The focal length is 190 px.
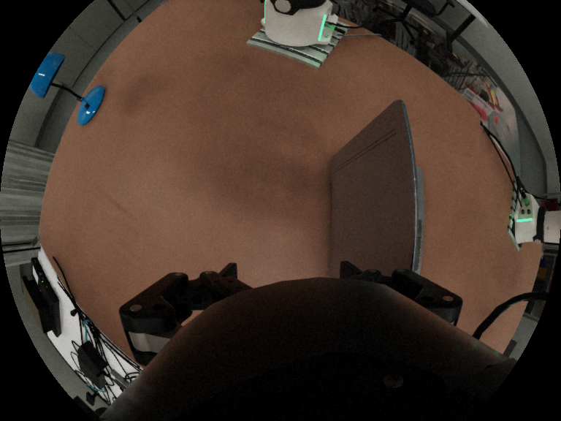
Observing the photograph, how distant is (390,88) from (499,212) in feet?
1.813

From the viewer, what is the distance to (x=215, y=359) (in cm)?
1.4

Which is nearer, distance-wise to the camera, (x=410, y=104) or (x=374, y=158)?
(x=374, y=158)

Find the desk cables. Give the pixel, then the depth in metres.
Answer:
(95, 327), 0.336 metres

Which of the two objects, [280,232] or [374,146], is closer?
[374,146]

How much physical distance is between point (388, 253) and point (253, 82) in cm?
40.1

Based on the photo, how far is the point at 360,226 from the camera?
0.721 feet

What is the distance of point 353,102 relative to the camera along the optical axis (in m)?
0.348

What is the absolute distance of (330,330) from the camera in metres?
0.016

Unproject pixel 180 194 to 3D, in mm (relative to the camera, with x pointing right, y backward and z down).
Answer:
(-196, -342, -32)

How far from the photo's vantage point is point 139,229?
0.340 meters

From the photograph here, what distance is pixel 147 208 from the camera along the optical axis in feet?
1.120

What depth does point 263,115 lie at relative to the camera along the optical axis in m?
0.346

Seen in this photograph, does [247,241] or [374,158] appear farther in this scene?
[247,241]

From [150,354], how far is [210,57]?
543mm

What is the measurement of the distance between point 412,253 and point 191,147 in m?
0.391

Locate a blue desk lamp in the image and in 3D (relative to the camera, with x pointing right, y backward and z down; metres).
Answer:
(92, 104), at (-0.577, -0.324, -0.326)

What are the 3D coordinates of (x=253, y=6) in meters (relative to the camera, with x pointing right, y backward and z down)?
(-0.083, -0.356, -0.630)

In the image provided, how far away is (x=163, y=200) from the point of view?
1.122ft
